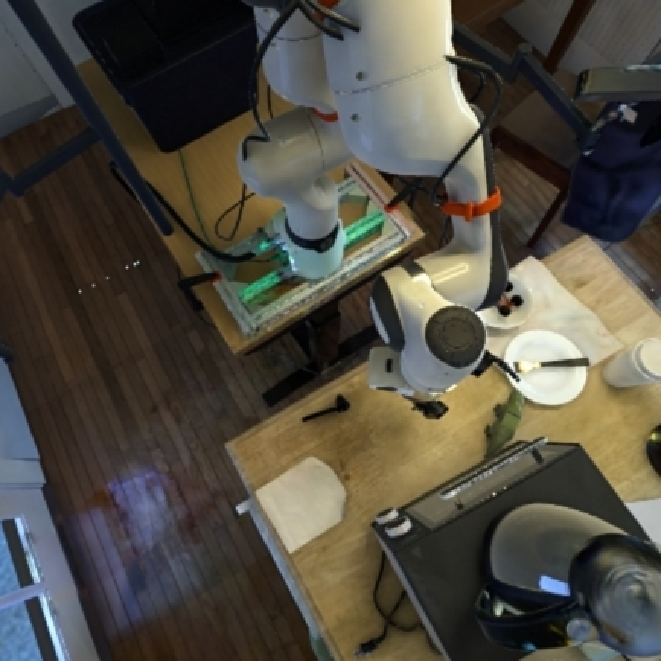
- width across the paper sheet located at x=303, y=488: 16.6cm
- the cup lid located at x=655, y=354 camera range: 73.9cm
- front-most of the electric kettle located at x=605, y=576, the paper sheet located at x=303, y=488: The electric kettle
